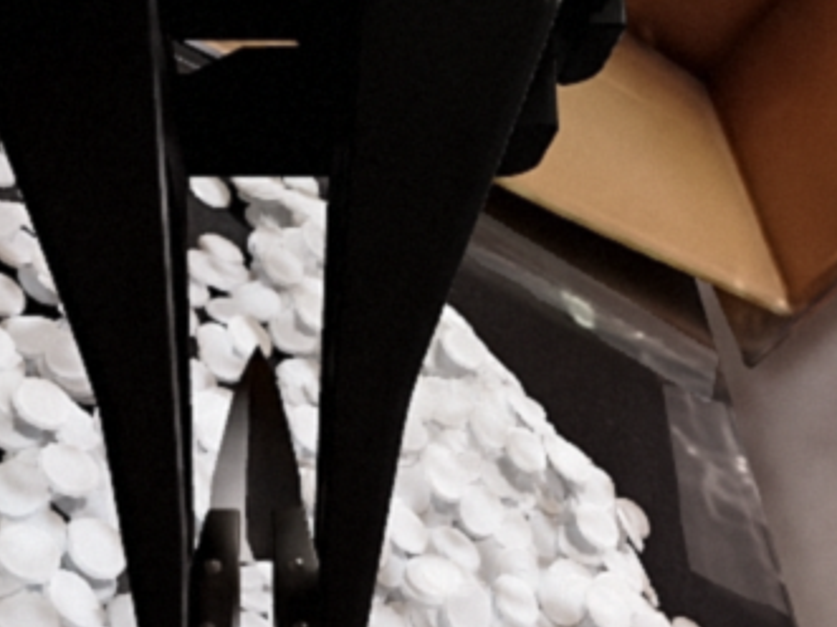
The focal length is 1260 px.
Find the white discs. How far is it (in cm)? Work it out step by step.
Position in the image: (466, 471)
Edges: (439, 434), (480, 538)
Apparent span = √((480 − 439)² + (538 − 434)²) = 112 px
Real span ≈ 3.1 cm
Depth = focal length × real span ÷ apparent span = 1260 × 3.1 ÷ 112 = 34.9 cm
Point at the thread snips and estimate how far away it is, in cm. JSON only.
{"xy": [236, 514], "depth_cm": 14.9}
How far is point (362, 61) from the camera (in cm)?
12.3
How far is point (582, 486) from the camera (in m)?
0.379
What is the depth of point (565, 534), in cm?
37.3
